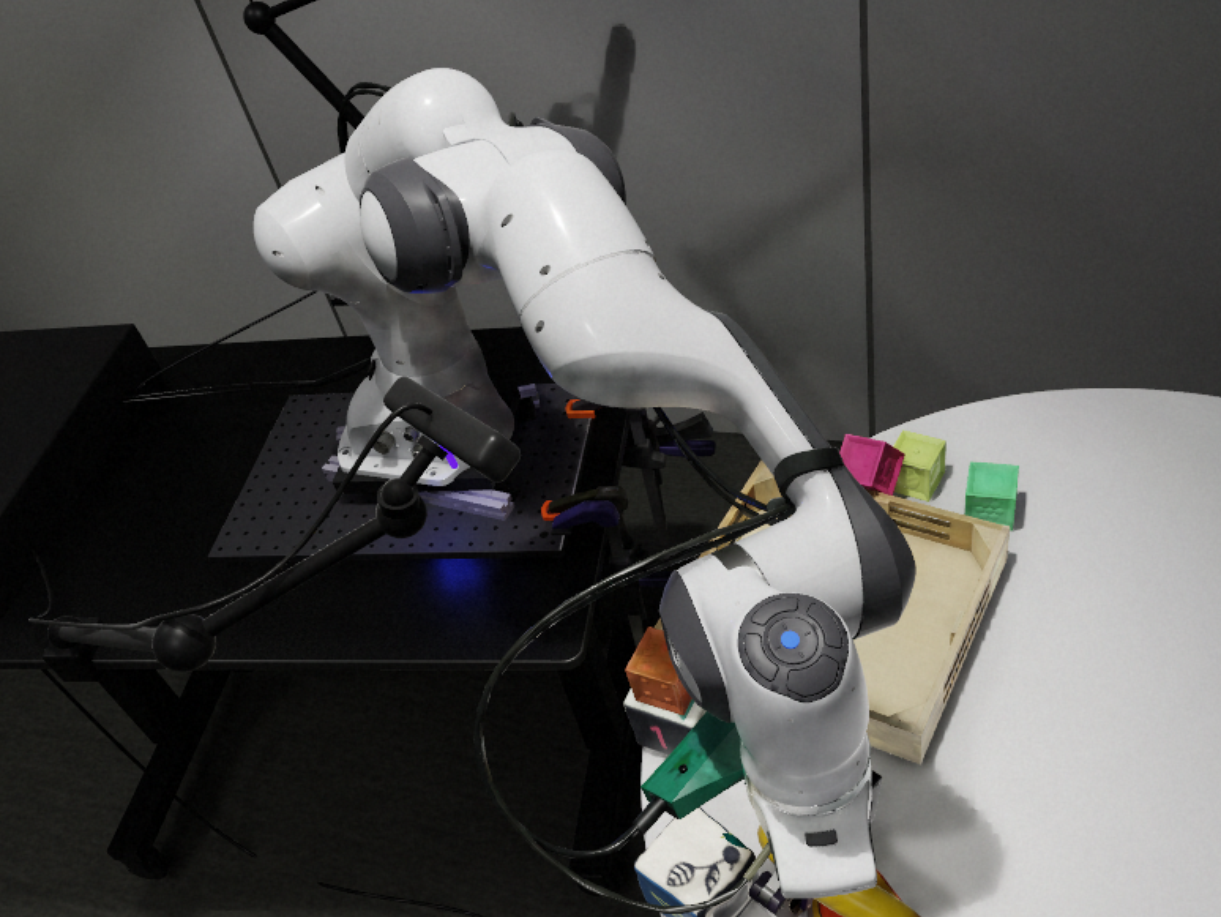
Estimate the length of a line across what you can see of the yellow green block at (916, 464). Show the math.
Real span: about 7.4 cm
Opposite edges: (909, 496), (924, 435)
Span in pixels = sqrt((924 - 909)^2 + (496 - 435)^2) = 63 px
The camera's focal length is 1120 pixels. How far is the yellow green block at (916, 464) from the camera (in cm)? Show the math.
Distance from the camera = focal length * real span / span in pixels = 1120 * 7.4 / 63 = 131.6 cm
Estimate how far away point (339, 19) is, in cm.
199.9
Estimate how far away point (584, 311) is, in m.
0.767
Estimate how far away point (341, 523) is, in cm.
139.7
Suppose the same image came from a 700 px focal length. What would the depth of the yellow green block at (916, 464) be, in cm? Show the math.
Distance from the camera = focal length * real span / span in pixels = 700 * 7.4 / 63 = 82.2 cm
